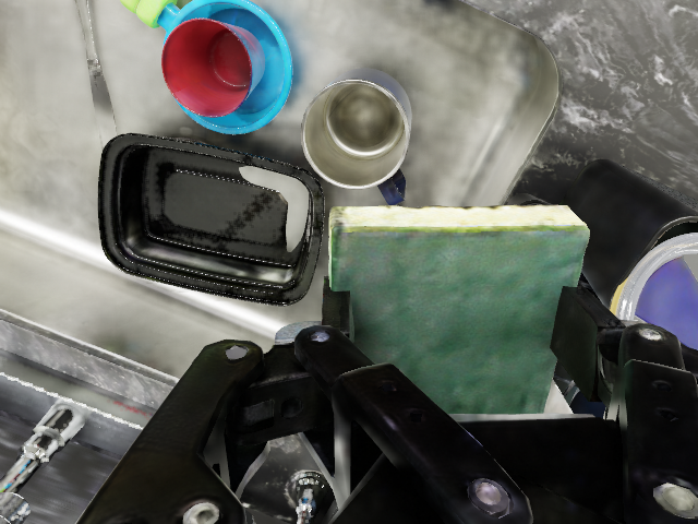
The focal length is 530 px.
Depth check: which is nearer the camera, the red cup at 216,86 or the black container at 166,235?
The red cup.
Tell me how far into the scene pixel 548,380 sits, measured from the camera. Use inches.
6.7 in.
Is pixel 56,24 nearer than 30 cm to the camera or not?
No.
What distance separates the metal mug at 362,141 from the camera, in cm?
51.6 cm.
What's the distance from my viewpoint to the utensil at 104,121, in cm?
55.0 cm.
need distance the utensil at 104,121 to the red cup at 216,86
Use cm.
13.6 cm.
